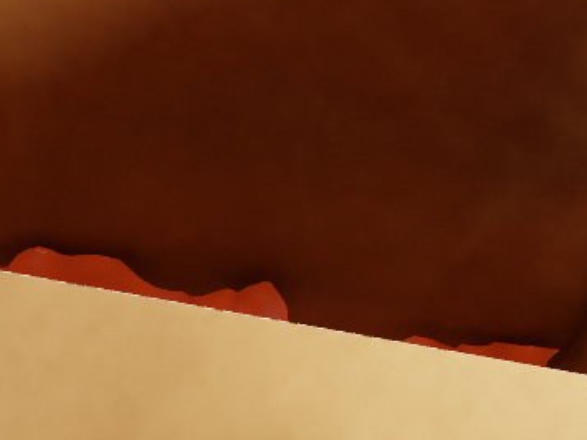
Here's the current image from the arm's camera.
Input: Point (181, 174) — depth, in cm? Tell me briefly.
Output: Roughly 51.8 cm from the viewpoint.
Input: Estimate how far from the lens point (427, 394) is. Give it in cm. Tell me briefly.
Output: 20.8 cm.
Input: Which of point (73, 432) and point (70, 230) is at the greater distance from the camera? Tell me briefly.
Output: Point (70, 230) is the more distant one.
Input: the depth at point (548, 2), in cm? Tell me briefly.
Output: Around 42.6 cm.
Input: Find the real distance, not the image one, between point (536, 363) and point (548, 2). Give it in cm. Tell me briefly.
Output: approx 19.8 cm
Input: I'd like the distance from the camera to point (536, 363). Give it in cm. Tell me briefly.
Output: About 58.1 cm from the camera.
